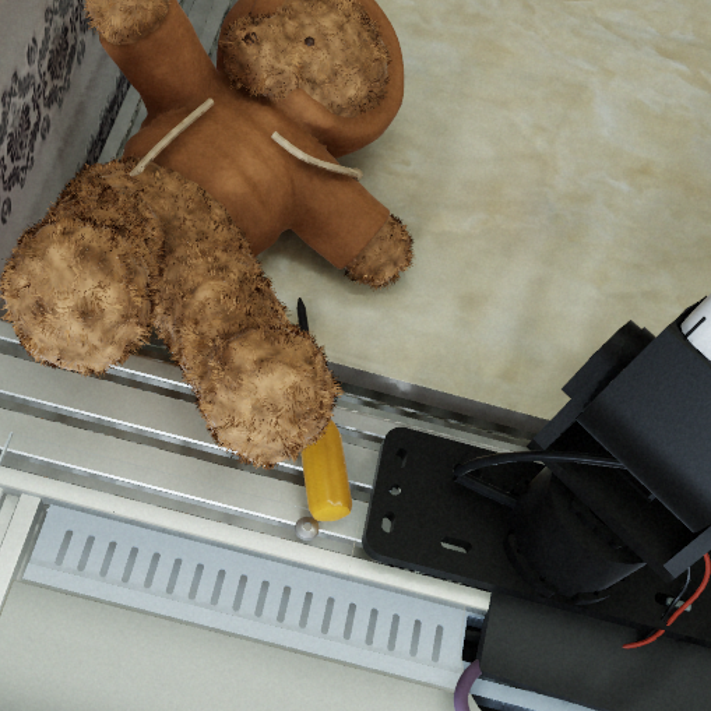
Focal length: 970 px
Could you estimate how far the brown plush toy at <157, 254> is from the camera?
About 45 cm.
How far away from the viewer does the spot at pixel <312, 66> sit?
About 52 cm.
What's the depth of the spot at pixel <572, 467> in this frame?
About 43 cm.
need distance the spot at pixel <312, 66> to the brown plush toy at <157, 254>
About 14 cm.
Which object lies further away from the lens, the spot at pixel <453, 257> or the spot at pixel <583, 569>?
The spot at pixel <453, 257>.
In the actual world, the spot at pixel <240, 57> is how far from the spot at pixel <159, 444>?
About 21 cm.
Distance of the spot at pixel <159, 444> from the lens?
About 51 cm.
